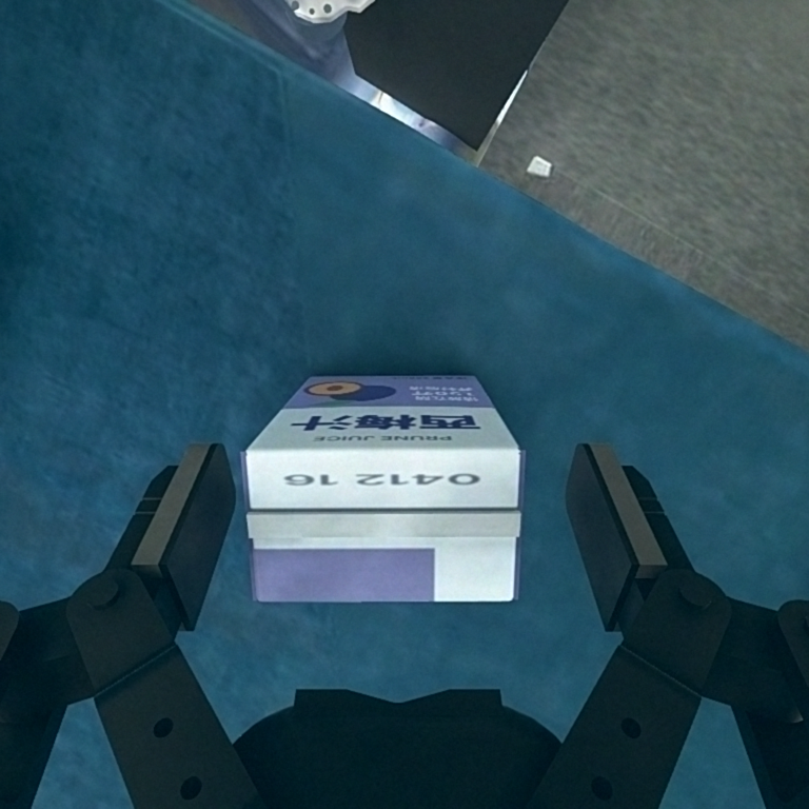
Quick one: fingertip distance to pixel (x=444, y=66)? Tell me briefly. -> Distance from the fingertips to pixel (x=444, y=66): 35.5 centimetres.
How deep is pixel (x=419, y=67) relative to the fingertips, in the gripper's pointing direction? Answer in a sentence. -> Pixel (x=419, y=67) lies ahead of the gripper tips, along the gripper axis, by 38.3 centimetres.
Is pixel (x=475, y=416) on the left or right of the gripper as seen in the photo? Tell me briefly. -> To center on pixel (x=475, y=416), the arm must translate right.
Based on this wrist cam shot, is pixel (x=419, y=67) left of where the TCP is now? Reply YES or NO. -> NO
